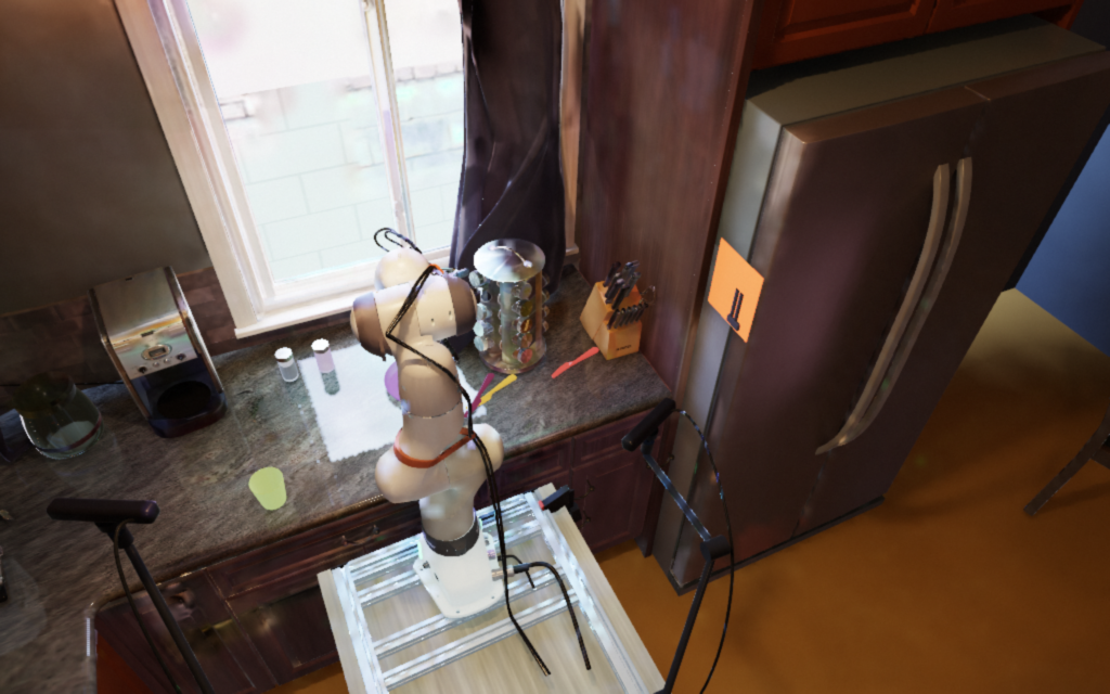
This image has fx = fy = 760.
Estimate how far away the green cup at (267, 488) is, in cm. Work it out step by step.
True size ≈ 9.6 cm
Edge pixels: (264, 468), (271, 509)
Size in pixels = √((271 - 264)² + (509 - 468)²) = 42 px
Distance = focal length · true size / size in pixels = 760 · 9.6 / 42 = 173.7 cm
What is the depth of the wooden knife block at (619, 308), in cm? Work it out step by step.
True size ≈ 16.1 cm
Edge pixels: (588, 298), (640, 316)
Size in pixels = √((640 - 588)² + (316 - 298)²) = 55 px
Distance = focal length · true size / size in pixels = 760 · 16.1 / 55 = 222.5 cm
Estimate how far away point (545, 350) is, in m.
2.168
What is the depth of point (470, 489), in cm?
149.6
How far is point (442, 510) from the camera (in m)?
1.527
